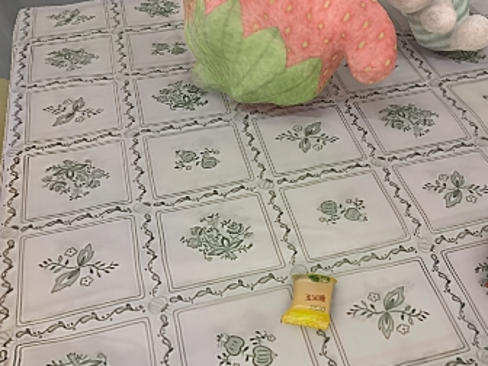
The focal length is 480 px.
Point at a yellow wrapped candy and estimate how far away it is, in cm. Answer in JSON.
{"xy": [304, 304], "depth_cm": 32.7}
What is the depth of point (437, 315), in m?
0.33
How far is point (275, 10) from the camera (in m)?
0.40
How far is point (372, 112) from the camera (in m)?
0.46
